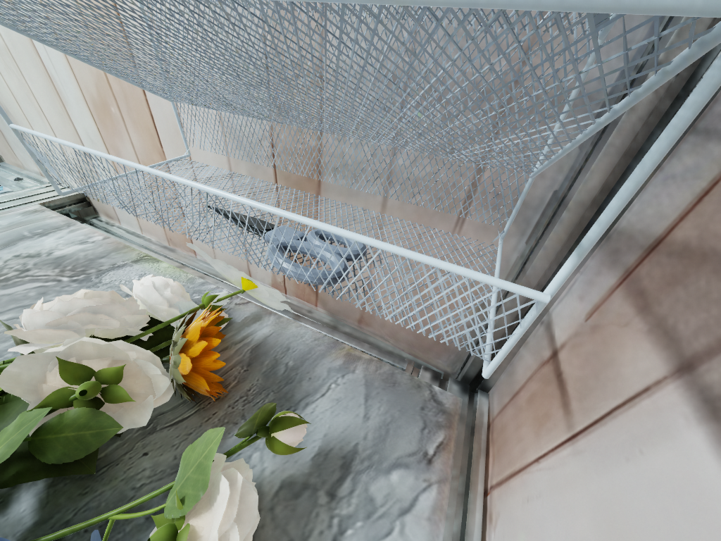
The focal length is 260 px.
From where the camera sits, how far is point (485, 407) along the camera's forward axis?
254mm

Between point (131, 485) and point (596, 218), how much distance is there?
0.339 metres

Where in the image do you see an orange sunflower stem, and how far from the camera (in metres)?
[189, 339], 0.189 metres

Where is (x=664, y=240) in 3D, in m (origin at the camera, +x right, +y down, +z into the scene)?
(0.136, -0.013, 0.117)

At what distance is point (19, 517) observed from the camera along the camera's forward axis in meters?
0.154

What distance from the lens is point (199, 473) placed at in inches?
5.36

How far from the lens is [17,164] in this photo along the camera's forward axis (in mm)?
561

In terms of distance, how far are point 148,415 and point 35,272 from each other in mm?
308

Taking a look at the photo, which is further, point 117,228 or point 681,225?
point 117,228

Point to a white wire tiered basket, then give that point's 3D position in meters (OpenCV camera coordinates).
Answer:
(708,89), at (0.060, -0.031, 0.045)

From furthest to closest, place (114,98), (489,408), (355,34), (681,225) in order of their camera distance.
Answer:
(114,98) → (489,408) → (681,225) → (355,34)

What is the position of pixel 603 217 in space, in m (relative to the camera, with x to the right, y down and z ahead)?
(0.058, -0.013, 0.062)

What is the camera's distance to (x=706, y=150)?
0.109 metres

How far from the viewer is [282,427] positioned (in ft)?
0.530

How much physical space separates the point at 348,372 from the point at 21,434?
195 mm

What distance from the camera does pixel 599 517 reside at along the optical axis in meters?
0.105

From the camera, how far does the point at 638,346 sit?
0.371 ft

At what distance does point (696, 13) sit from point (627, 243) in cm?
13.5

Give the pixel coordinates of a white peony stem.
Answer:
(79, 318)

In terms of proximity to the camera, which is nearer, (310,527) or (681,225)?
(681,225)
